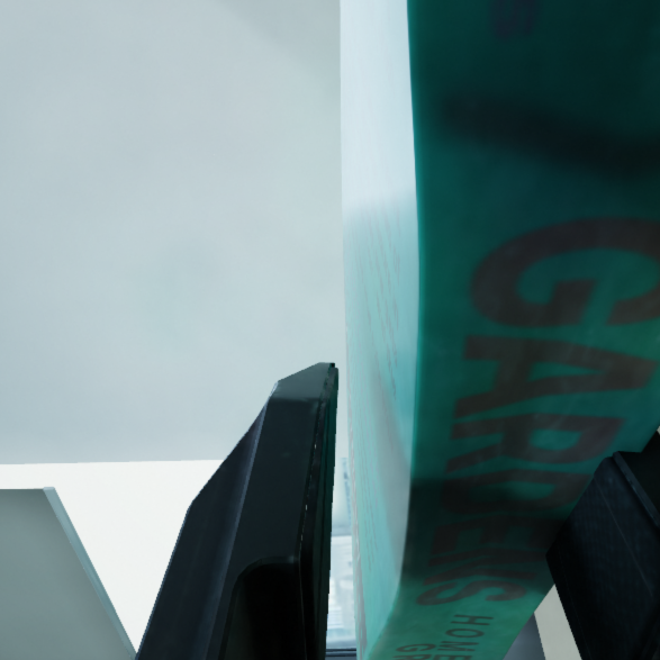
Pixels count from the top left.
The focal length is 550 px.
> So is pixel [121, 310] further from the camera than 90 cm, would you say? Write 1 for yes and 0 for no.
1
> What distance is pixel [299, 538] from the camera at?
roughly 5.3 cm
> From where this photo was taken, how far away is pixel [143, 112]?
roughly 103.2 cm
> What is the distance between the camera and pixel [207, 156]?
roughly 110.1 cm
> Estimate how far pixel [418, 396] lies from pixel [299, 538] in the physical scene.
roughly 1.8 cm
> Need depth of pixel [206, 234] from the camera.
roughly 124.1 cm
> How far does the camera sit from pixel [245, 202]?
roughly 118.2 cm
